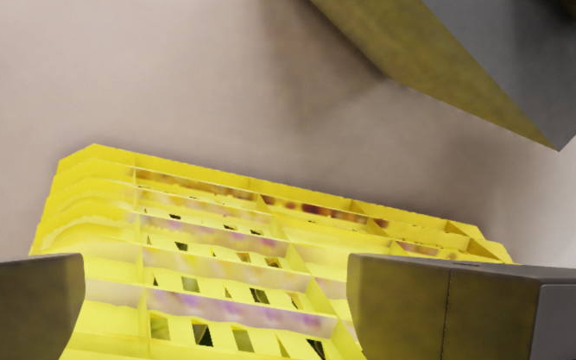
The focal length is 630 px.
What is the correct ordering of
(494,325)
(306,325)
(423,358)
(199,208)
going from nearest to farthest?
(494,325), (423,358), (306,325), (199,208)

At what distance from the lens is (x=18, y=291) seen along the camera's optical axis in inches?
4.04

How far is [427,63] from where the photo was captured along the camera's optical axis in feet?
1.081

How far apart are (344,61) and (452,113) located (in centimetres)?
9.6

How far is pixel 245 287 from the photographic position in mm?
291

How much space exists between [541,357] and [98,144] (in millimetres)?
371

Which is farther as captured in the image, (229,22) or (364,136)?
(364,136)

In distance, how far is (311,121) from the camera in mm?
455

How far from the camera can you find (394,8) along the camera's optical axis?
28.7 centimetres

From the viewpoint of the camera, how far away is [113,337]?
0.199m

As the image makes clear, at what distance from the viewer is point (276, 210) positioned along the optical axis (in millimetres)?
418

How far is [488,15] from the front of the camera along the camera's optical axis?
25.8 cm

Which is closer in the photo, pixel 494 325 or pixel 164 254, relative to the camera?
pixel 494 325

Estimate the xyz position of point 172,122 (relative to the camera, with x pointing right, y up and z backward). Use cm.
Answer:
(-7.9, 4.0, -42.9)

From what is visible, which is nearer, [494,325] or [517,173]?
[494,325]

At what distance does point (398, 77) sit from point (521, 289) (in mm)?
362

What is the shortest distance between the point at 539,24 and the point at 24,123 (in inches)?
12.09

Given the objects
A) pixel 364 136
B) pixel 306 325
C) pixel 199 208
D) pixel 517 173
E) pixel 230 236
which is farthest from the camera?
pixel 517 173

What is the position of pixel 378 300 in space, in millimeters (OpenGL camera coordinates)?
(17, -22, -118)

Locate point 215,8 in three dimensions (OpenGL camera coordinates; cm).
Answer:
(-4.8, 11.2, -41.2)

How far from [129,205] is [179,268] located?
0.079m

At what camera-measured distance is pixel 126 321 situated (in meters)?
0.230
